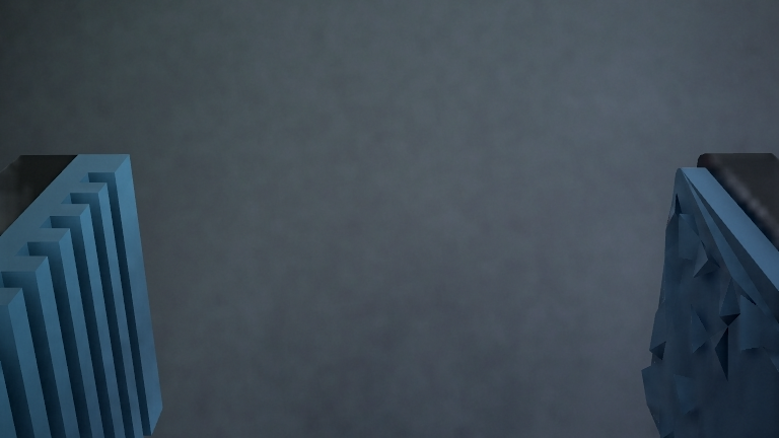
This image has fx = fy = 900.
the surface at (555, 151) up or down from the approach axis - Down.
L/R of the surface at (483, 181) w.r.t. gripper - Right.
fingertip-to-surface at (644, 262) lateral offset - Right 0.044 m.
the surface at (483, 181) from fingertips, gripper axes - Right 0.016 m; down 0.024 m; forward 0.085 m.
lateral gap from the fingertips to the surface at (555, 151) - Right 0.028 m.
